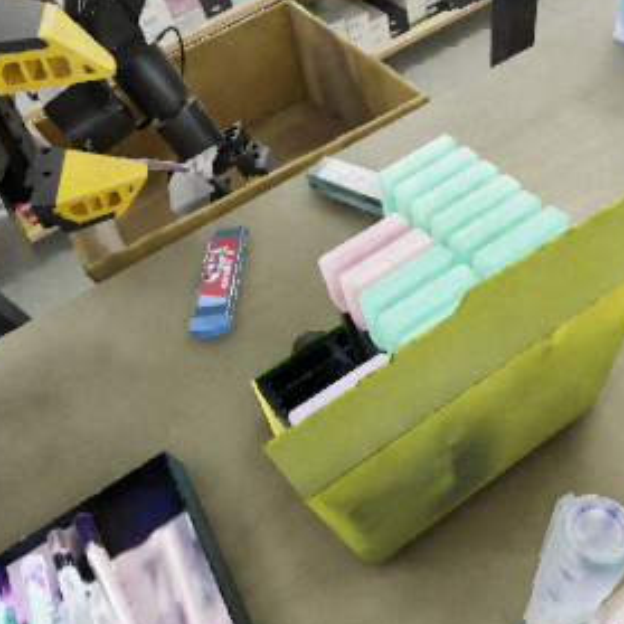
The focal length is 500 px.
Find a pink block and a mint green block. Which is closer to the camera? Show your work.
Pink block: pixel (392, 258), depth ≈ 21.6 cm
Mint green block: pixel (408, 164), depth ≈ 24.8 cm
Compare the depths: 21.6 < 24.8
Answer: pink block
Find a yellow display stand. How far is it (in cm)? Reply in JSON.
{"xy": [432, 410], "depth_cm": 17.7}
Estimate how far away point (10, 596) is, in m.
0.283
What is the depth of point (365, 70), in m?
0.582
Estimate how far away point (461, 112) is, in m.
0.473
